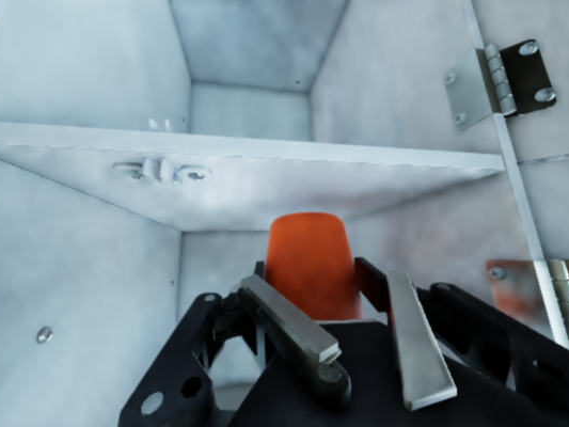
[request] Depth of the spot at pixel (83, 249) from the viewer?
(A) 172 millimetres
(B) 119 millimetres
[reply] (B) 119 millimetres
[request] Depth of the spot at pixel (364, 169) from the viewer?
(A) 211 millimetres
(B) 429 millimetres
(C) 104 millimetres
(D) 871 millimetres
[reply] (C) 104 millimetres
[request] Depth of the spot at pixel (66, 157) from the viewer?
(A) 77 millimetres
(B) 17 millimetres
(C) 36 millimetres
[reply] (A) 77 millimetres
[request] Depth of the spot at pixel (93, 317) from the viewer?
(A) 128 millimetres
(B) 65 millimetres
[reply] (A) 128 millimetres
[request] Depth of the spot at pixel (125, 158) from the viewer?
(A) 81 millimetres
(B) 156 millimetres
(C) 300 millimetres
(D) 577 millimetres
[reply] (A) 81 millimetres
[request] Depth of the spot at pixel (122, 19) from the viewer?
(A) 158 millimetres
(B) 107 millimetres
[reply] (A) 158 millimetres
[request] Has the spot at pixel (414, 337) got more than 40 millimetres of space between it and the camera?
(A) Yes
(B) No
[reply] (A) Yes
